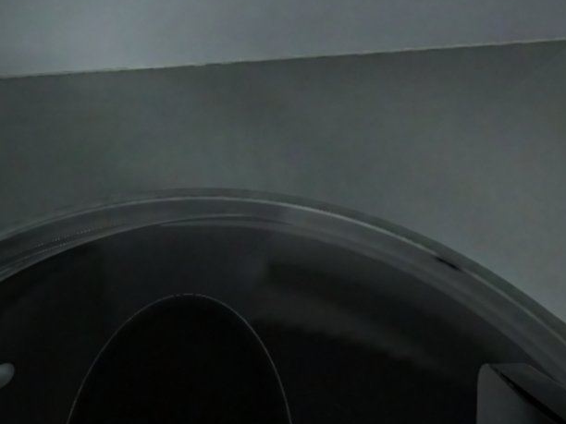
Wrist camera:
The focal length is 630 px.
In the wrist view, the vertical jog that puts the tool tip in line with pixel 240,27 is 0.138m up.
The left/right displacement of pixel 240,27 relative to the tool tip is 0.020m to the right.
